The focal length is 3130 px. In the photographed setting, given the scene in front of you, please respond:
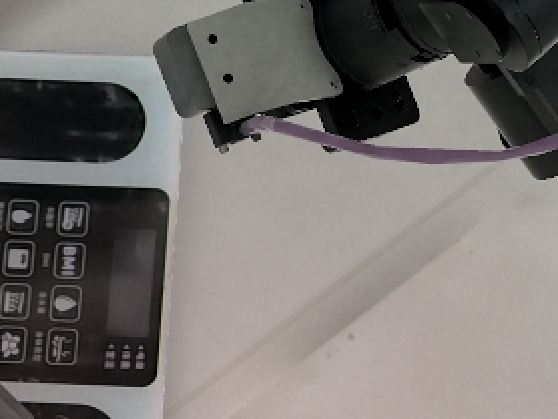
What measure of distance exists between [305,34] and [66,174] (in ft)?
0.601

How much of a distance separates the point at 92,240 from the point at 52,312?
4.4cm

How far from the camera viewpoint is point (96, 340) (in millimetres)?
1594

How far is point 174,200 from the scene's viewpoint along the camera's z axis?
162.3 centimetres

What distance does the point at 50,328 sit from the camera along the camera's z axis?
5.239 ft

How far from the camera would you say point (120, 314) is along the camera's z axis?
159.9 cm

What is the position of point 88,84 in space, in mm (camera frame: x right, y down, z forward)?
(-100, -66, 1651)

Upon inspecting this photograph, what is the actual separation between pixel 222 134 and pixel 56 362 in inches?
6.76

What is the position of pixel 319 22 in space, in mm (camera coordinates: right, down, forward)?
(20, -90, 1514)

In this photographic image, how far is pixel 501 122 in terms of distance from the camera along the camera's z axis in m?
1.494

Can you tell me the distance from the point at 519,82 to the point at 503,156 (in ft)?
0.313

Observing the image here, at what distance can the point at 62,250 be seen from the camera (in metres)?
1.614

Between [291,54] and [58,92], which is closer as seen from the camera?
[291,54]

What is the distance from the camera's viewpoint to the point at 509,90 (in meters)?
1.478

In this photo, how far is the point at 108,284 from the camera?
160.6cm

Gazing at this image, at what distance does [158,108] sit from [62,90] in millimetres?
52

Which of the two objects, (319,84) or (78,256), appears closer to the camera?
(319,84)

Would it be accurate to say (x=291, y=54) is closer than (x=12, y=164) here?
Yes

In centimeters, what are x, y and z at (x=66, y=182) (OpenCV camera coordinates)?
(-11.0, -1.4, 162.9)

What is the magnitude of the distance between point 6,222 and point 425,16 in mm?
274

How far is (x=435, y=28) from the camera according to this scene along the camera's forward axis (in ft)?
4.841
